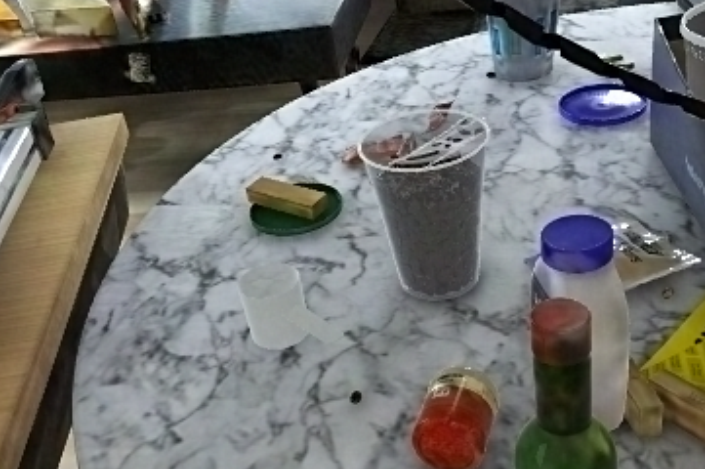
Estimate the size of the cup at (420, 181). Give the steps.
True size ≈ 14.2 cm
Edge pixels: (410, 294), (427, 109)
Size in the image = √((427 − 410)² + (294 − 109)²) = 186 px
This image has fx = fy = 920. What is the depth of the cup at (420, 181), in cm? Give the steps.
Depth = focal length × true size / size in the image = 920 × 14.2 / 186 = 70.2 cm
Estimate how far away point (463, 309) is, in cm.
68.9
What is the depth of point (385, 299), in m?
0.714
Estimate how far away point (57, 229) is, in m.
0.780
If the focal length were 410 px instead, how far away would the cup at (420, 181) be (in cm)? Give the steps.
Depth = focal length × true size / size in the image = 410 × 14.2 / 186 = 31.3 cm
